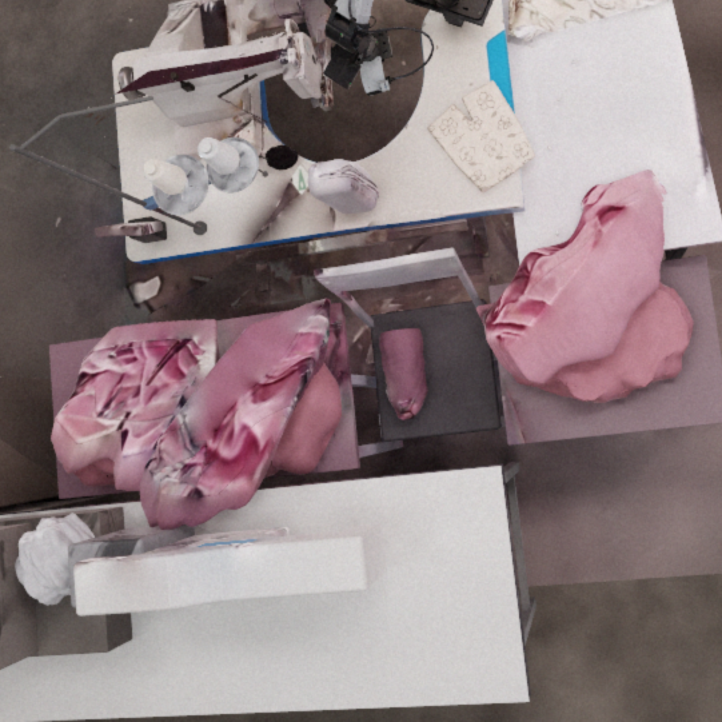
Not the length, the width: how wide is the pink garments @ (235, 465) (cm)? Leave out the unit.
Answer:
25
How long is the pink garments @ (235, 465) please (cm)? Leave out the unit.
Answer:
45
If I drew a straight line from the thread cone @ (167, 183) to the thread stand @ (198, 179), how long would it be (cm)? Leave out the unit.
Answer:
10
